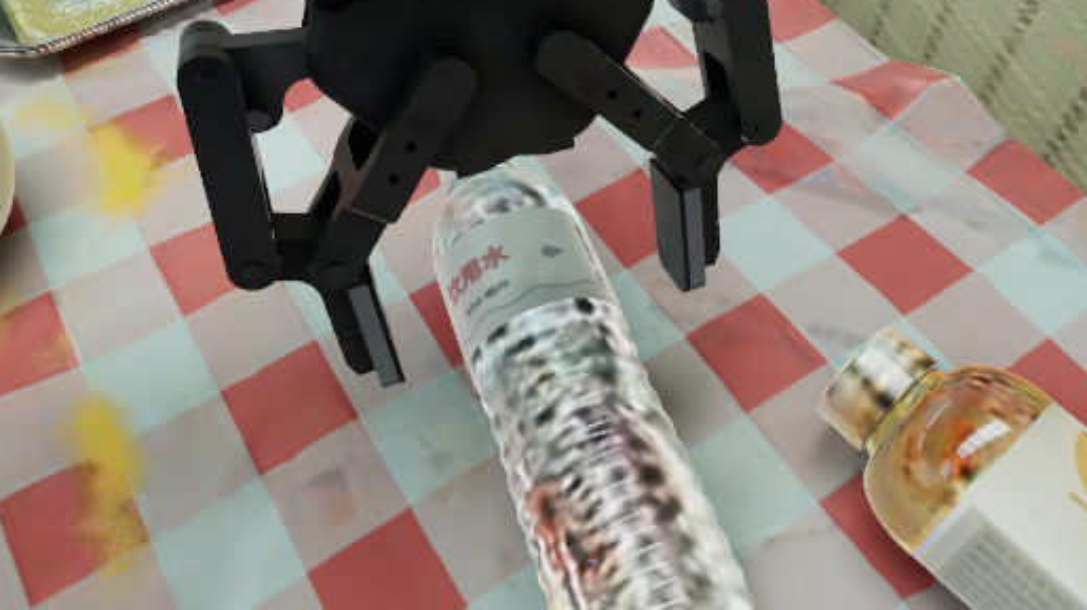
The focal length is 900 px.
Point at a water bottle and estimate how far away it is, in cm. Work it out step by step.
Pixel: (587, 473)
Edges: (506, 470), (664, 411)
Size in the image = √((664 - 506)² + (470 - 411)²) = 169 px
Physical size ≈ 5.2 cm
Depth = focal length · physical size / size in the image = 900 · 5.2 / 169 = 27.7 cm
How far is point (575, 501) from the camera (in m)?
0.257
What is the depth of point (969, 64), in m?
0.581
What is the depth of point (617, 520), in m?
0.252
